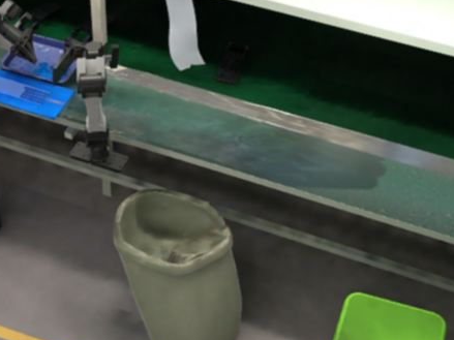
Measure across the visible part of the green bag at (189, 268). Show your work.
Physical size ~ 38.9 cm
Edge pixels: (128, 278), (234, 262)
Apparent size = sqrt((234 - 128)**2 + (278 - 262)**2) = 107 px
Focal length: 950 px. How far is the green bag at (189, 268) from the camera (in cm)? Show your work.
Depth = focal length * physical size / apparent size = 950 * 38.9 / 107 = 345.4 cm
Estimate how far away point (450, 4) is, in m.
3.153
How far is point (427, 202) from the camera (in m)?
3.183
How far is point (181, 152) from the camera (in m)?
3.342
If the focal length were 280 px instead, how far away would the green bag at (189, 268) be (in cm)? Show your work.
Depth = focal length * physical size / apparent size = 280 * 38.9 / 107 = 101.8 cm
